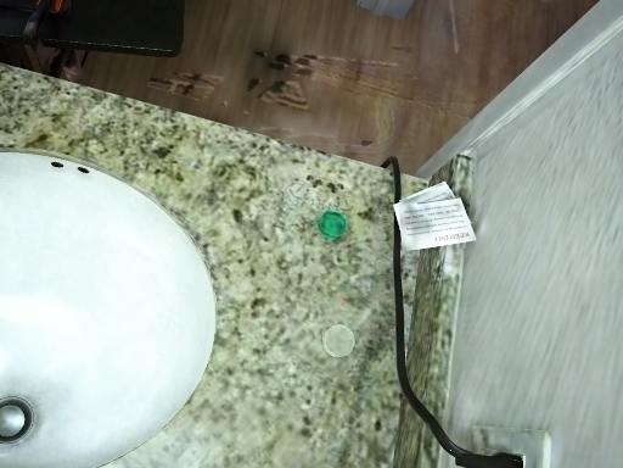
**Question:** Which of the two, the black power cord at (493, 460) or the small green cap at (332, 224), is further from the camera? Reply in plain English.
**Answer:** The small green cap is farther.

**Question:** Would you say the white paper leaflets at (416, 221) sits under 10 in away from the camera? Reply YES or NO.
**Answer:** NO

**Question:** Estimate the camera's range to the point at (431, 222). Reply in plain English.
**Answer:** It's 25.3 in away.

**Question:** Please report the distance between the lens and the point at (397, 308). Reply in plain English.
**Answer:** Estimated at 22.4 in.

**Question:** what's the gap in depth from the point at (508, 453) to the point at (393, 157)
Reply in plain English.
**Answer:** Roughly 12.5 in farther from the camera.

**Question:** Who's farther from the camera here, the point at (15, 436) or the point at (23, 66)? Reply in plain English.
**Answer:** The point at (23, 66) is more distant.

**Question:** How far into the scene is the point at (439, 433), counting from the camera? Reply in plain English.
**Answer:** Close to 18.2 in.

